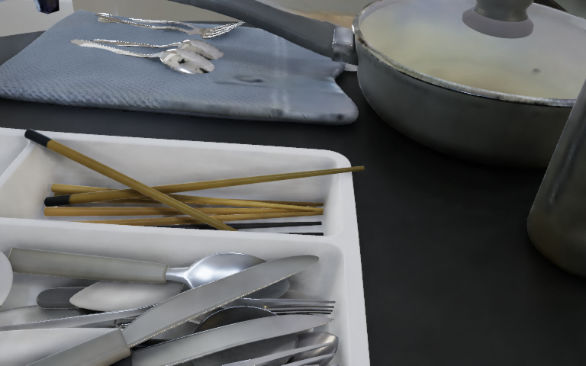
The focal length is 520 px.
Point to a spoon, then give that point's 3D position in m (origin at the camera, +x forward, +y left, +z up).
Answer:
(191, 275), at (0.295, 0.058, -0.053)

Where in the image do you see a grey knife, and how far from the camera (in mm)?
[117, 340], 244 mm

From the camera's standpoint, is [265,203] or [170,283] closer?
[170,283]

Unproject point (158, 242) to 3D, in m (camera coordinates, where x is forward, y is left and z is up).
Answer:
(0.298, 0.077, -0.034)

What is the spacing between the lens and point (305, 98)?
50.6 cm

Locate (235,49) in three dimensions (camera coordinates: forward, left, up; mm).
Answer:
(585, 65, 151)

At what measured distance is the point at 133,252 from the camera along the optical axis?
0.302m

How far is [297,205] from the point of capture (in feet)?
1.260

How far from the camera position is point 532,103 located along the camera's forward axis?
38.9 centimetres

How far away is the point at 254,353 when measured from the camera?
26.7cm

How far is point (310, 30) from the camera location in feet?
1.662

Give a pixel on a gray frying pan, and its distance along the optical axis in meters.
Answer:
[396, 98], 0.448 meters

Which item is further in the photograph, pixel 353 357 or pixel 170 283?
pixel 170 283

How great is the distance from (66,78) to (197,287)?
321 millimetres

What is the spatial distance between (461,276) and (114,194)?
242 mm

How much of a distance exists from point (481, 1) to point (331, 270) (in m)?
0.309

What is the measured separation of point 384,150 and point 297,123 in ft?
0.286

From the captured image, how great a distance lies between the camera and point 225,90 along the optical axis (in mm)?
505

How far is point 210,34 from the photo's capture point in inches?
24.06

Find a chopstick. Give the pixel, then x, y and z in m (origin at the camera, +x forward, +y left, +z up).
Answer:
(293, 174), at (0.353, 0.000, 0.005)

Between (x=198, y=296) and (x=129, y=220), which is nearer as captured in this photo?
(x=198, y=296)
